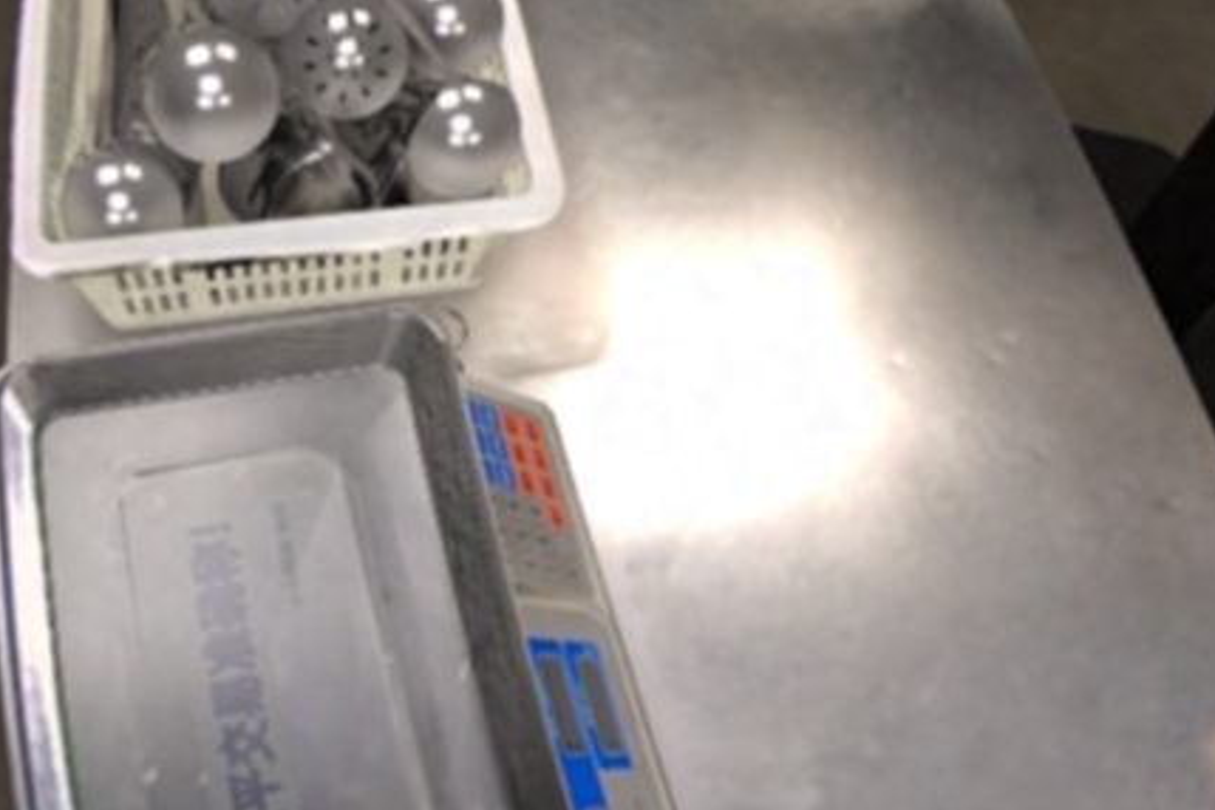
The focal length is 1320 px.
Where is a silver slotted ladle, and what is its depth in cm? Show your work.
Pixel: (380, 89)
Endpoints: (315, 107), (376, 0)
Size in the image = sqrt((376 - 315)^2 + (107 - 0)^2) = 123 px
True size: about 7.0 cm
Distance = focal length * true size / size in the image = 1320 * 7.0 / 123 = 75.1 cm
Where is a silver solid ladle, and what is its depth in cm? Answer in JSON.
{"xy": [477, 111], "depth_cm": 72.3}
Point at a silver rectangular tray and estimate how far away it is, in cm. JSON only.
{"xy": [369, 743], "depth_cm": 54.5}
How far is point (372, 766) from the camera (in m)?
0.540
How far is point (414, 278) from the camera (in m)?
0.806
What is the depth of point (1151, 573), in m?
0.818
